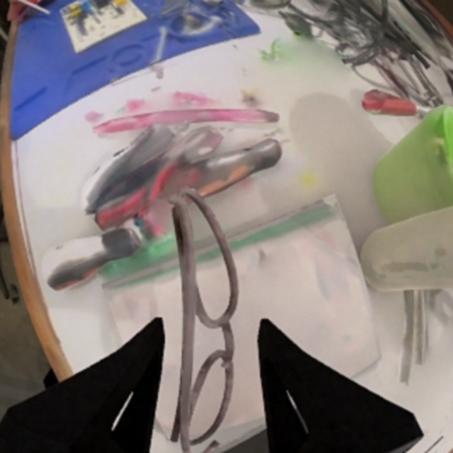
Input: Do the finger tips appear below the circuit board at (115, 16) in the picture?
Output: yes
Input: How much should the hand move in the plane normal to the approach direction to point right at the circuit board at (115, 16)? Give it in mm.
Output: 124 mm to the left, 249 mm up
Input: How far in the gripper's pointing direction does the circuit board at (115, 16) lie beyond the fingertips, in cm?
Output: 22.4 cm
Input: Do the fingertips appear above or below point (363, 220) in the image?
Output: below
